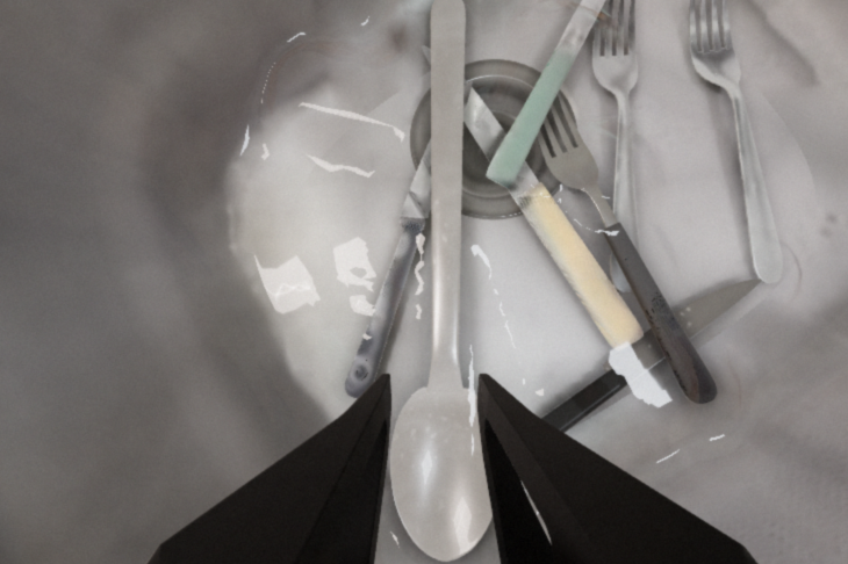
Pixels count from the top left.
(1) How do I reposition the tool tip sideways and up or down so it's aimed at the dark grey handled utensil at (710, 391) in meters?
Solution: right: 0.134 m and down: 0.031 m
(2) Could you tell me how far to the left or right the grey handled utensil at (353, 383) is from the fingers in meters?
Solution: left: 0.041 m
(3) how far the spot at pixel (121, 325) from gripper fingers
Answer in meters.
Solution: approximately 0.124 m
(4) how much sideways and how much vertical for the gripper to target the steel fork at (754, 186)
Answer in meters.
Solution: right: 0.172 m and up: 0.058 m
(5) What is the projected distance from the fingertips to the steel fork at (754, 186) along the approach direction in meters?
Solution: approximately 0.090 m
(6) Move the end effector until it points at the spot at pixel (29, 259) — how far in each direction, sideways and vertical in meters?
Solution: left: 0.138 m and up: 0.043 m
